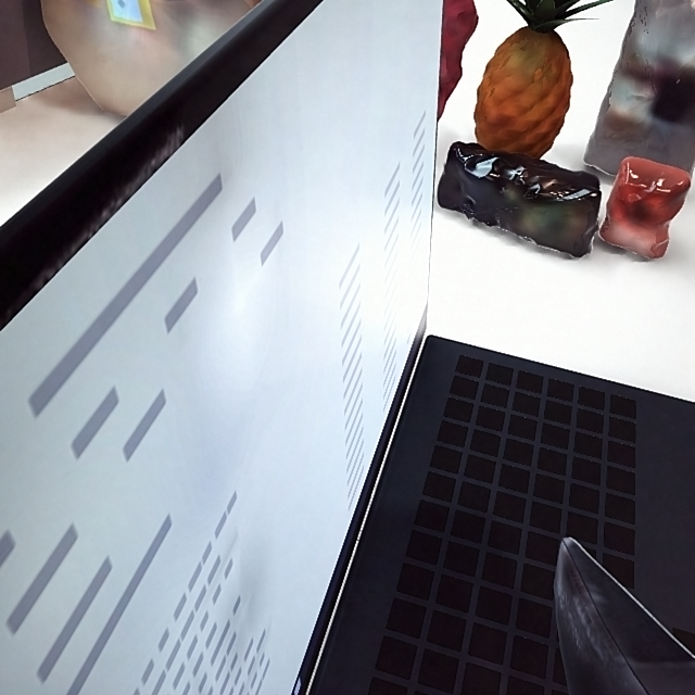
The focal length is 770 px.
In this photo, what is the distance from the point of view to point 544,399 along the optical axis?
17.29 inches

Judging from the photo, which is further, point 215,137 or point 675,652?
point 215,137

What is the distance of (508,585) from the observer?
1.144 ft

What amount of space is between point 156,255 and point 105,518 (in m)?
0.044

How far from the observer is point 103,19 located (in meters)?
0.607

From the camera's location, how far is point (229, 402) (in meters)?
0.171

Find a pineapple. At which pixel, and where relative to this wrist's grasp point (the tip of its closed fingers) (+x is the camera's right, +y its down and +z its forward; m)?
[527, 89], offset (0.152, -0.228, 0.479)

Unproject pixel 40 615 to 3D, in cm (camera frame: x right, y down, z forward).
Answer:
(-4.5, 3.9, 11.2)

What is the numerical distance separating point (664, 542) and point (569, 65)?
1.251ft

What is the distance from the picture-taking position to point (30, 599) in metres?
0.109

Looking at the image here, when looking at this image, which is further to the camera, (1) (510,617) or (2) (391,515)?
(2) (391,515)

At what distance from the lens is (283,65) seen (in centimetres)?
16.9

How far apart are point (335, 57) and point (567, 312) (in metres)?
0.366

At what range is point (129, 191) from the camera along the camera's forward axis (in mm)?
116

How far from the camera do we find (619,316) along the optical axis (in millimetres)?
532

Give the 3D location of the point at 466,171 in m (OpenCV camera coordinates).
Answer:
(0.089, -0.132, 0.572)

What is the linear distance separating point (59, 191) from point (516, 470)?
332 mm

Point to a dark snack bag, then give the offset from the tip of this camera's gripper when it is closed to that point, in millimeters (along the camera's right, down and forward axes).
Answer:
[526,193], offset (145, -143, 450)

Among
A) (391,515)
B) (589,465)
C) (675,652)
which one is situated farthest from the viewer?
(589,465)
